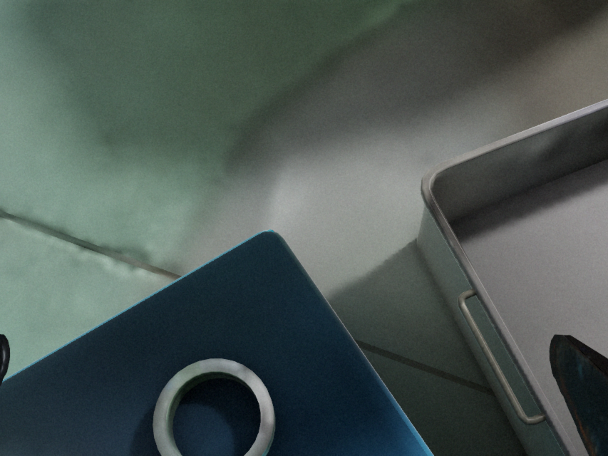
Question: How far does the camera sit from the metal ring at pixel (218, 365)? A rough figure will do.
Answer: It's 29 cm away.

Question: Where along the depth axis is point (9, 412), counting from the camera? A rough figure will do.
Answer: It's 29 cm away.

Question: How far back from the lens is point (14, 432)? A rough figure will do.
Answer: Somewhere near 29 cm.

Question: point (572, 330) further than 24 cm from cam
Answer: Yep.

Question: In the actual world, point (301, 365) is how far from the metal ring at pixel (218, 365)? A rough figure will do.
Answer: That's roughly 4 cm.

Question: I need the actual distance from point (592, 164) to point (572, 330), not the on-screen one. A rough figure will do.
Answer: My estimate is 17 cm.

